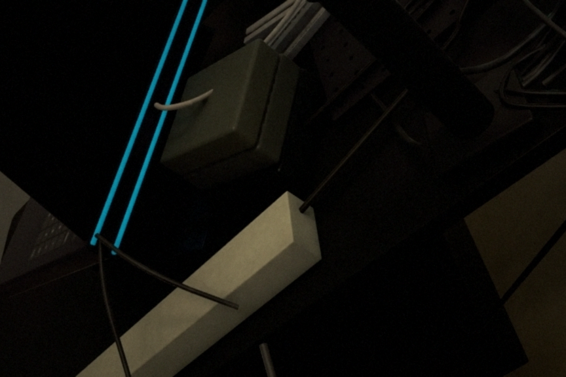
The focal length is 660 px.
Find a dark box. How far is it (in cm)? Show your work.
Location: (239, 86)
Endpoints: (203, 166), (243, 47)
Size in pixels = √((243 - 203)² + (166 - 47)²) = 126 px
Physical size ≈ 11.8 cm
Distance from the camera = focal length · physical size / size in pixels = 660 · 11.8 / 126 = 61.8 cm
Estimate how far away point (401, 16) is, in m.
0.399
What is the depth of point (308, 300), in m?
0.535
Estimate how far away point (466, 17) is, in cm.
55.4
